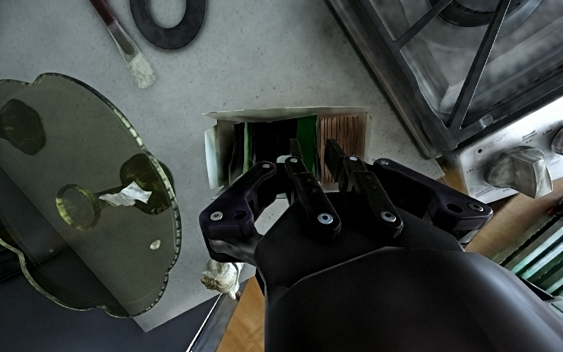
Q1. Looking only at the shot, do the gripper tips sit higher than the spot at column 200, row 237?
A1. Yes.

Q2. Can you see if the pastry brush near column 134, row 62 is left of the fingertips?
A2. yes

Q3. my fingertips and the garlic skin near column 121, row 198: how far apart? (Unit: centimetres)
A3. The gap is 21.4 cm.

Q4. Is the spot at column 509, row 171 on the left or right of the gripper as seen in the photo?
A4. Right, judging by the image.

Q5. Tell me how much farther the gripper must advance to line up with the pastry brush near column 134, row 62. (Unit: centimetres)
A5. Roughly 19.0 cm.

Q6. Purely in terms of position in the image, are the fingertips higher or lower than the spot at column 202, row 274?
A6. The fingertips are higher in the image.

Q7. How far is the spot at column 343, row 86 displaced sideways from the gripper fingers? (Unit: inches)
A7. That's 2.5 in to the right.

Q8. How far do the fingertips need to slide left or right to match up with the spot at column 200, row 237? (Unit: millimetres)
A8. My estimate is 170 mm to the left.

